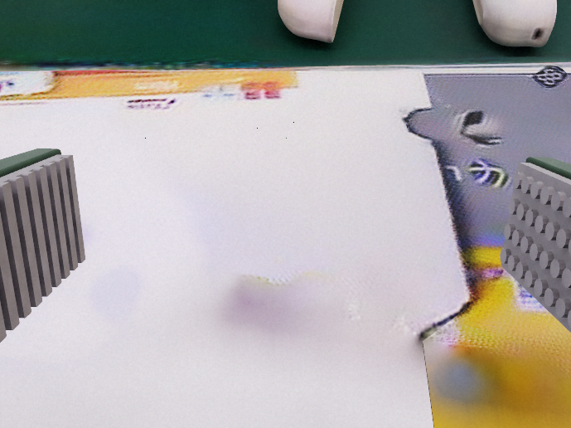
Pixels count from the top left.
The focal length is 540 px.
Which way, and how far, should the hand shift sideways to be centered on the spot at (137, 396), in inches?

Left 2.6 inches.

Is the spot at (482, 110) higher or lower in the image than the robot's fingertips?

Higher.

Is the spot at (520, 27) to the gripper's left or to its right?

Right.

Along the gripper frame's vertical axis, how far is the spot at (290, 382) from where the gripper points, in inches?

Down 4.0 inches.

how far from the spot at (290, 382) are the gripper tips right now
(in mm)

131 millimetres.

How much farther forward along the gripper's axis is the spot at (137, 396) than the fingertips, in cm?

7.7 centimetres.

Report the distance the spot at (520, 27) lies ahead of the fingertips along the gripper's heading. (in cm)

23.1 centimetres.

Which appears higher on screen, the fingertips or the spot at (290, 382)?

The fingertips.

